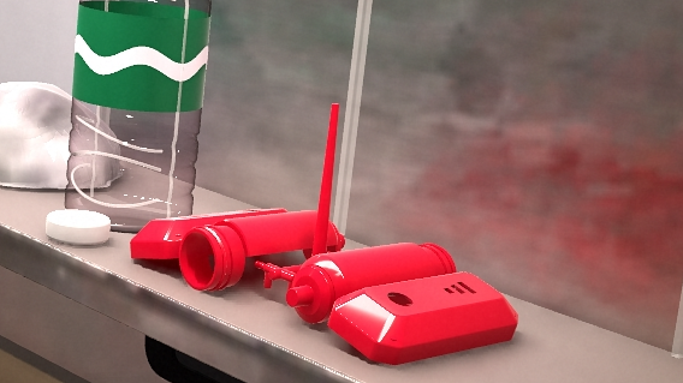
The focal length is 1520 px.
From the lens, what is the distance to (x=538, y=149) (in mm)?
734

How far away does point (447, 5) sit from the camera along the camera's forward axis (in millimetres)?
768

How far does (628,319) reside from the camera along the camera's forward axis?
0.70m

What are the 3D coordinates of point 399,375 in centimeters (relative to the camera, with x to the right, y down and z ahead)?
(2.3, 7.4, 61.5)

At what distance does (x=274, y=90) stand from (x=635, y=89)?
0.798ft

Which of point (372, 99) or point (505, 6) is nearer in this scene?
point (505, 6)

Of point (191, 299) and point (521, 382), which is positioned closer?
point (521, 382)

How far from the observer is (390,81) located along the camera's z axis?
0.80 meters

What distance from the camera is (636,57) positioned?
2.265 ft

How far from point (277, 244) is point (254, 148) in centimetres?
17.6

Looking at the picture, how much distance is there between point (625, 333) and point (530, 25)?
15.3cm

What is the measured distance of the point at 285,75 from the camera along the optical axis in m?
0.86

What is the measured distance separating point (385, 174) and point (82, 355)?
0.38 m

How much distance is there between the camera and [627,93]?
2.282 feet

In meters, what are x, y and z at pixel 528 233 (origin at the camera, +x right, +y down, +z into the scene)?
(0.091, 0.020, 0.742)

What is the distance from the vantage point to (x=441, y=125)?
30.57 inches
